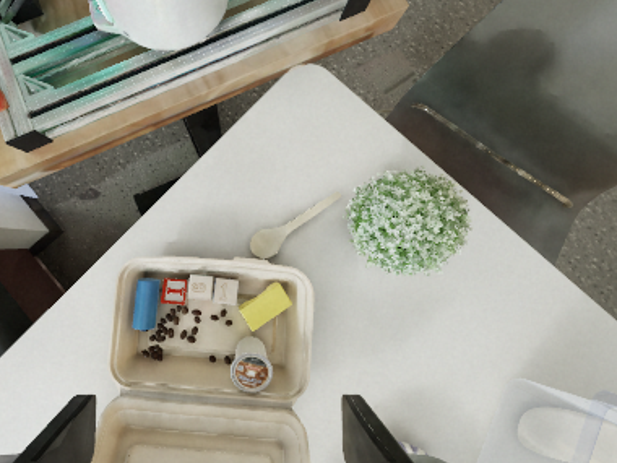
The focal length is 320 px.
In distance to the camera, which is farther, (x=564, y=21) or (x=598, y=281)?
(x=598, y=281)

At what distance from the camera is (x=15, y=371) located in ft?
1.155

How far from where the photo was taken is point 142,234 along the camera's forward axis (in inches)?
15.53

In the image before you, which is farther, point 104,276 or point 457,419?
point 457,419

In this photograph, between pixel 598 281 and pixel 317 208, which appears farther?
pixel 598 281

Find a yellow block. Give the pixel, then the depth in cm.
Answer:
[270, 309], 40.1 cm

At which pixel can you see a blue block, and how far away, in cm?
(146, 294), 36.8 cm

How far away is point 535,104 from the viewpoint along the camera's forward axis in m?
0.802

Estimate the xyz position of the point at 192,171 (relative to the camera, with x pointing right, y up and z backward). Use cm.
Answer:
(-17.0, 8.6, -41.3)

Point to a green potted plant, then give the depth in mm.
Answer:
(408, 233), 352 mm

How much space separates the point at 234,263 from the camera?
1.256 feet

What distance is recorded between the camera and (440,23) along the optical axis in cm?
134.7

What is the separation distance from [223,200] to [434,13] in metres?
1.376

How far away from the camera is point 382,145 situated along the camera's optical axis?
1.572 ft

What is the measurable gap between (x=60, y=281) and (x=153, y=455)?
3.184 feet

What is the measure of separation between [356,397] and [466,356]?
42.7cm

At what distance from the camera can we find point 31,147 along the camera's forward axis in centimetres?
31.3

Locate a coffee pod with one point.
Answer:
(258, 374)

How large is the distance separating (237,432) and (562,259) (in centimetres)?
140.5

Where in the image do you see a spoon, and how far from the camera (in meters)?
[270,246], 0.435 meters

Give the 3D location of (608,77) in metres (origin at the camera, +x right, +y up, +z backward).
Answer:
(0.523, 0.296, -0.720)

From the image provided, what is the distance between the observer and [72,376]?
0.370m
